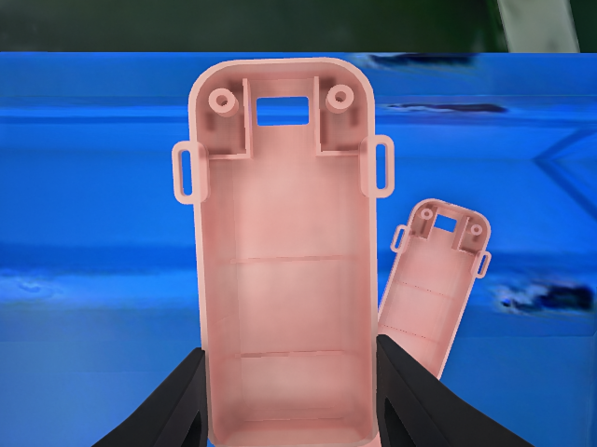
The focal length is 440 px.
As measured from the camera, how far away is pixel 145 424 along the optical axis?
74 mm

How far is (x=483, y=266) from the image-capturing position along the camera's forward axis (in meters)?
0.23

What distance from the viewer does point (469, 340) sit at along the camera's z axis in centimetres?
24.2

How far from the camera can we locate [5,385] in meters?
0.23

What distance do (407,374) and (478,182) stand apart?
0.17m

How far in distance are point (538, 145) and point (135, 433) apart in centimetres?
20.5

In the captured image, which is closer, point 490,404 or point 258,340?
point 258,340

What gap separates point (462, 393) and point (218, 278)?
7.48 inches

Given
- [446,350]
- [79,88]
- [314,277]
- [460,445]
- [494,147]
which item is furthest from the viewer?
[446,350]

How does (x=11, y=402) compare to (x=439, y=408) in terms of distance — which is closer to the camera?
(x=439, y=408)

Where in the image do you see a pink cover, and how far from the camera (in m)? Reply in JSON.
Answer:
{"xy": [311, 332], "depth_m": 0.115}

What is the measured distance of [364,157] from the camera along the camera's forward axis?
0.10 metres

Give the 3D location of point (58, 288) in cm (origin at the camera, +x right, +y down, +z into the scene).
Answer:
(-12.5, 3.4, 23.2)

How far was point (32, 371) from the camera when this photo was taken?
23.5cm

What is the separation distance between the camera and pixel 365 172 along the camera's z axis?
102 mm

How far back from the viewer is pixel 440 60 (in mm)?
140

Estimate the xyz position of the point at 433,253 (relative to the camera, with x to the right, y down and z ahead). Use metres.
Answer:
(0.071, 0.016, 0.235)

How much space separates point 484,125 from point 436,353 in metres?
0.12
